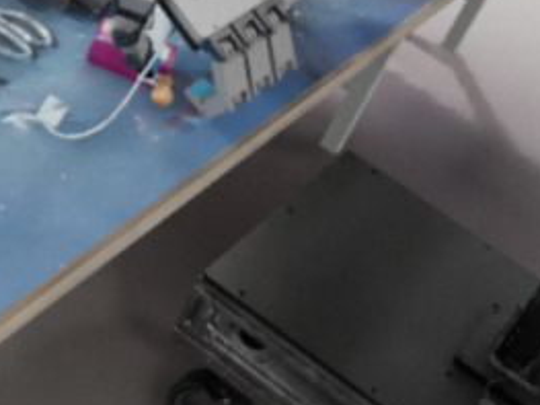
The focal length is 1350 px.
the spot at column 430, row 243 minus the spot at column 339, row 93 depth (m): -1.06
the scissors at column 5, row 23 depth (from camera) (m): 1.50
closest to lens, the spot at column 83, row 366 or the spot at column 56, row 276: spot at column 56, row 276
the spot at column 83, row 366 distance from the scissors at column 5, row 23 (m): 0.87
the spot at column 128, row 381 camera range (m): 2.25
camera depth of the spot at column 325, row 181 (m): 2.24
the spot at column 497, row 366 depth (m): 1.96
